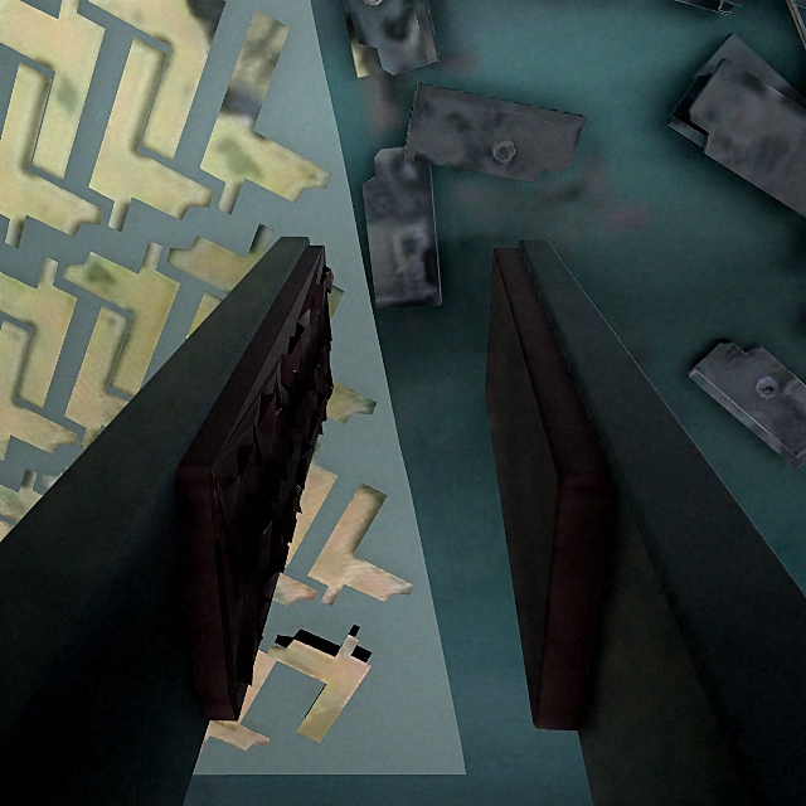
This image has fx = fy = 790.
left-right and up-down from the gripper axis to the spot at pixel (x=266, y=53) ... 1.9 centimeters left and 3.0 centimeters up
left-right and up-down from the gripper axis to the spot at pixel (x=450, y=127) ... 0.4 centimeters right and 2.2 centimeters up
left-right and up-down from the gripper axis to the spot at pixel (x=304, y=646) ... 1.8 centimeters left and 6.1 centimeters down
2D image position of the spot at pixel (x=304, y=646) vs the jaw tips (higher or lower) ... lower
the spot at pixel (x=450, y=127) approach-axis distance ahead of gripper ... 1.1 centimeters
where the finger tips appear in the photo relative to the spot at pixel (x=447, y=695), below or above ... above
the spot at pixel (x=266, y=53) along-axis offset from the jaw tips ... 1.5 centimeters
